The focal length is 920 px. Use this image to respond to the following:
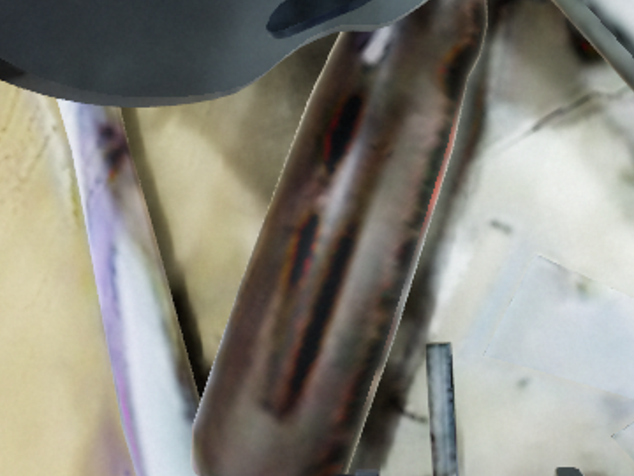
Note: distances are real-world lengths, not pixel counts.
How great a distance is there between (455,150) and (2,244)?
0.07 meters

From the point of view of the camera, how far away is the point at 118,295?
12.8cm

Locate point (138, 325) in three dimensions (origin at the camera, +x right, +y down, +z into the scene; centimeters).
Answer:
(-2.4, 1.2, 12.7)

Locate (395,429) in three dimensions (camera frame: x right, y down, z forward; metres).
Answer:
(0.011, 0.027, 0.129)

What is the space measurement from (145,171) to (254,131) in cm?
1.7

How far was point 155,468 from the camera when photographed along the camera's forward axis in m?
0.13

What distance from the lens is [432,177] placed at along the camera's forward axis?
0.11 meters

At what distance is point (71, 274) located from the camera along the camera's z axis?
14.1cm

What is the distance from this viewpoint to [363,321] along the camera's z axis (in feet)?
0.36

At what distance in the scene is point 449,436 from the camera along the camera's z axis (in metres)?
0.12

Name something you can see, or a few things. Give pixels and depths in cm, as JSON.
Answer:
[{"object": "grey motor", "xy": [141, 9], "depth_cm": 7.9}, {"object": "screwdriver", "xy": [374, 198], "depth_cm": 10.9}, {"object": "dark grey bolt", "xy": [441, 355], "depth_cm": 12.3}]

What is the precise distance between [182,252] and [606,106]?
2.47 inches

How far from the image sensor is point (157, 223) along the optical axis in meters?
0.14

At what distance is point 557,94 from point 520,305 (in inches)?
1.13

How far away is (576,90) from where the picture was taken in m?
0.12
